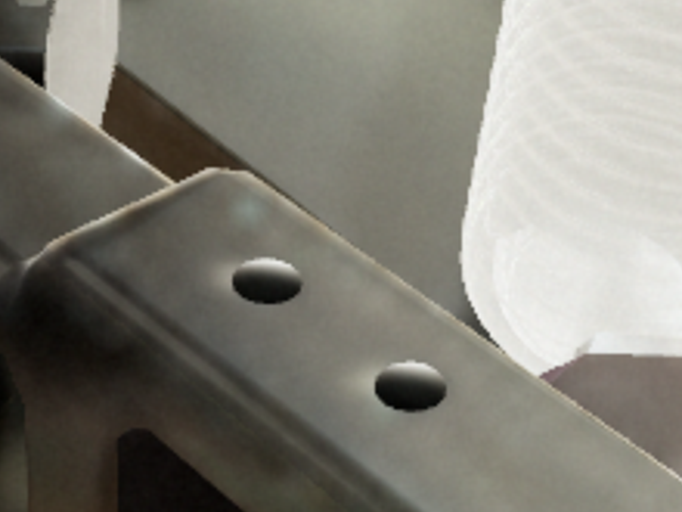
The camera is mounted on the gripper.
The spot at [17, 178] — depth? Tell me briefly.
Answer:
Its depth is about 104 mm.
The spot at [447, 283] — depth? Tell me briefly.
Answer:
Its depth is about 439 mm.
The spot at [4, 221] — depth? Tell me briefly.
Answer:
Its depth is about 101 mm.
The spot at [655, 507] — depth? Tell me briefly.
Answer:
Its depth is about 82 mm.
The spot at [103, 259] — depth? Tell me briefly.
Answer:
Its depth is about 93 mm.
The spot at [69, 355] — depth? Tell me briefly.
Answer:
Its depth is about 95 mm.
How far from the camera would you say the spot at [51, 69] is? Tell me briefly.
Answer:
Close to 124 mm.
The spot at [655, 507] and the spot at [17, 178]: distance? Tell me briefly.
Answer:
Approximately 38 mm.
